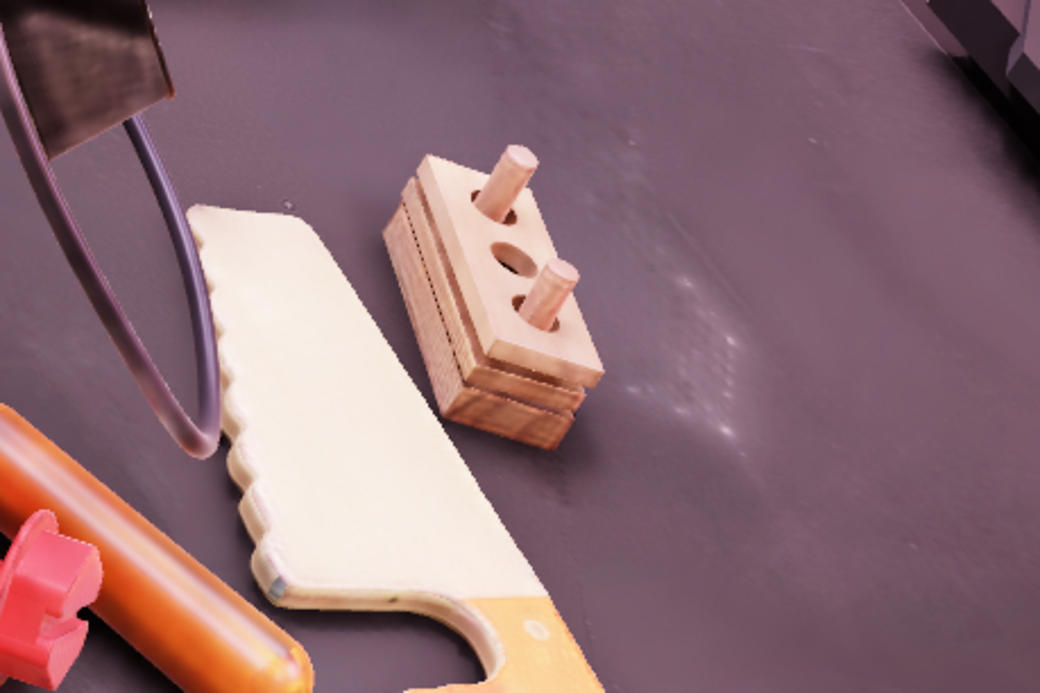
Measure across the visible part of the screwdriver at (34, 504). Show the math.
True span ≈ 1.9 cm
Endpoints: (7, 536), (74, 459)
Span in the image = sqrt((74 - 7)^2 + (536 - 459)^2) = 102 px
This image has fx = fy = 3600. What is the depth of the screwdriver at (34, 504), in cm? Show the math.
Distance from the camera = focal length * true span / span in the image = 3600 * 1.9 / 102 = 67.1 cm
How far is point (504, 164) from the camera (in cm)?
82.4
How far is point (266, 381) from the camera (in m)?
0.763
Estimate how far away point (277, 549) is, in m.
0.719
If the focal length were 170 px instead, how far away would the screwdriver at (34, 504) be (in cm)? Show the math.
Distance from the camera = focal length * true span / span in the image = 170 * 1.9 / 102 = 3.2 cm
